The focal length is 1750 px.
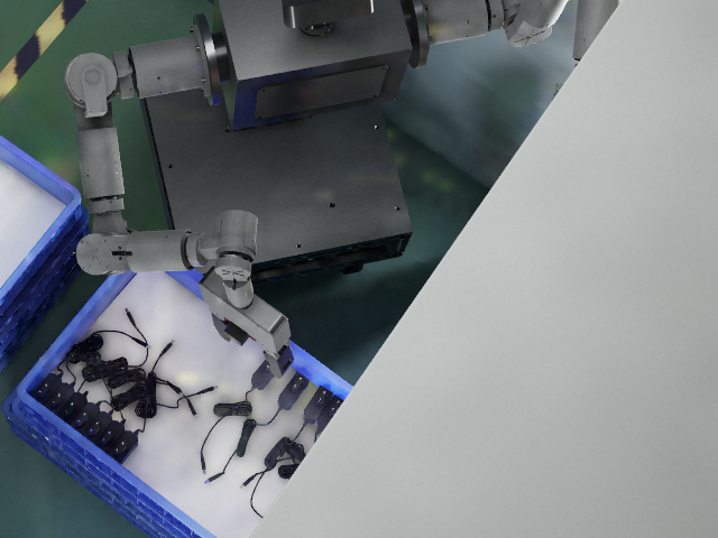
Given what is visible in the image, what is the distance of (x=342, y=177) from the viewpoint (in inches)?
153.49

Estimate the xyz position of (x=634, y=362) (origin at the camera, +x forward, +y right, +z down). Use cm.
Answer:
(253.4, 39.9, 13.6)

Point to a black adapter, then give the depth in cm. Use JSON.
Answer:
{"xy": [132, 395], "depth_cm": 361.9}

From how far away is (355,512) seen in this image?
7.952 ft

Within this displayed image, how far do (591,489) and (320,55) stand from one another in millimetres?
996

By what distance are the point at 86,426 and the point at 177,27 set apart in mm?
1259

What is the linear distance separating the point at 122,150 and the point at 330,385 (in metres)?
1.001

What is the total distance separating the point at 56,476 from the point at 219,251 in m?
1.227

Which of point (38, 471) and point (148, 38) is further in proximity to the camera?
point (148, 38)

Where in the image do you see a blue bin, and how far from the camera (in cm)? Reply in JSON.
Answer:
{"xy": [91, 309], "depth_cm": 357.1}

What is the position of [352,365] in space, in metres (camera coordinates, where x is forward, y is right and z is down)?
(4.194, -0.015, 0.233)

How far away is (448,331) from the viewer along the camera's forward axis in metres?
2.516

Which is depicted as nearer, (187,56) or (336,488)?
(336,488)

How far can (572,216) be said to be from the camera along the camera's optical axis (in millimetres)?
2589

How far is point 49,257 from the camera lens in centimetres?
383.0

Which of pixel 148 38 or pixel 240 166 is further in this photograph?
pixel 148 38

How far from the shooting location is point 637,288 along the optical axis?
256.8cm

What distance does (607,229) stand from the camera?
8.497 feet

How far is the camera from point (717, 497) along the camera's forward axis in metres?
2.490
